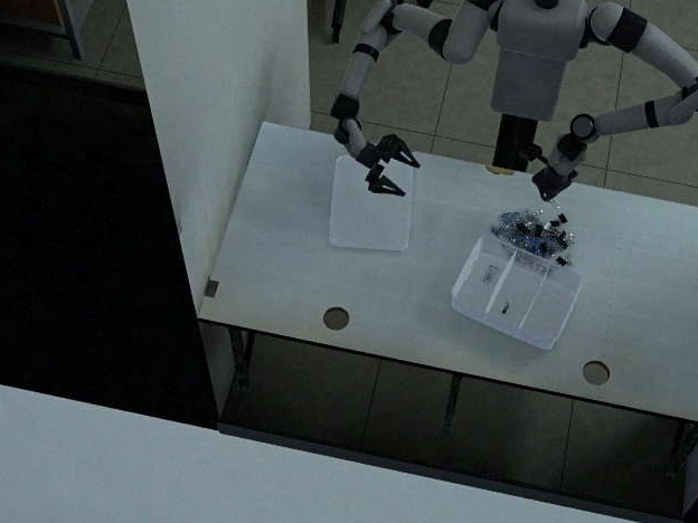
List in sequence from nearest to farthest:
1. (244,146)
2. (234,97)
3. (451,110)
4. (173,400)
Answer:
1. (234,97)
2. (244,146)
3. (173,400)
4. (451,110)

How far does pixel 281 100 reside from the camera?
3.467m

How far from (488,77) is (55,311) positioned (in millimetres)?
1684

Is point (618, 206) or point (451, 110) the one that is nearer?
point (618, 206)

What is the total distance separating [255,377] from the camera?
3714 millimetres

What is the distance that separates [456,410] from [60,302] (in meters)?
1.274

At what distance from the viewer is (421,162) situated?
3.203m

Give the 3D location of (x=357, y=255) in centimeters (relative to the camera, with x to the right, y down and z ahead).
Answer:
(2.1, -1.6, 306.4)

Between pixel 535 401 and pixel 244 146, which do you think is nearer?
pixel 244 146

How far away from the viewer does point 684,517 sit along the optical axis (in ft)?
11.186

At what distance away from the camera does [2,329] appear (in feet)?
12.432

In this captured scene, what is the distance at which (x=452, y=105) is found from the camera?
422.2 centimetres

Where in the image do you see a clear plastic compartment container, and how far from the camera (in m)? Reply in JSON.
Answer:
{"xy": [519, 281], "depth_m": 3.028}

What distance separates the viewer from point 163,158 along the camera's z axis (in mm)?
2389

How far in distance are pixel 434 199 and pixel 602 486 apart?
3.459 feet

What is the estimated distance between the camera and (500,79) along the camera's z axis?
2.987 meters

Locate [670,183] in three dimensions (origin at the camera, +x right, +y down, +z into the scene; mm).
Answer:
(1093, -264, 4070)

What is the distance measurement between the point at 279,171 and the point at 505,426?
107.9cm
